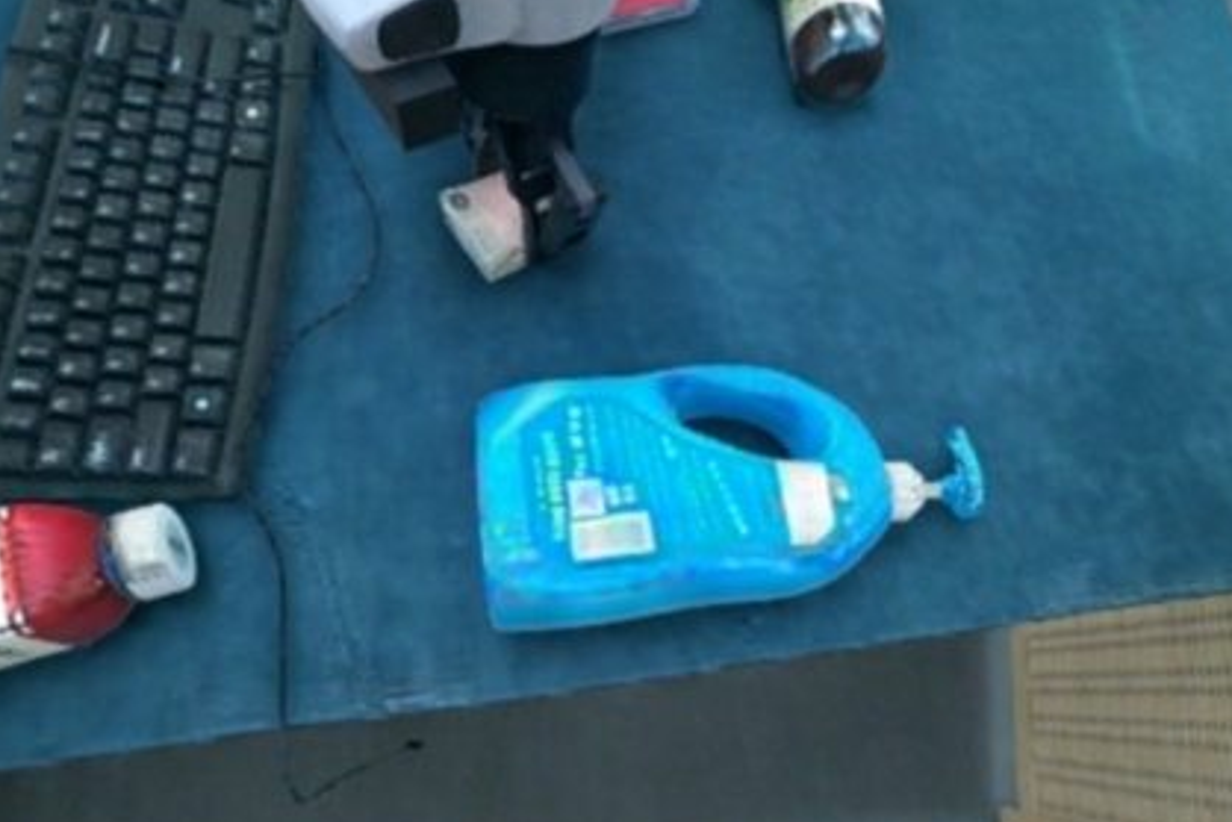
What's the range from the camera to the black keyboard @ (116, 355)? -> 14.8 in.
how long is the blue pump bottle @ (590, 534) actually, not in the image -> 8.5 in.
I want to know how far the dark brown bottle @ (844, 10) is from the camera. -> 19.9 in.
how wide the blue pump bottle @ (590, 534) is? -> 4.9 in.
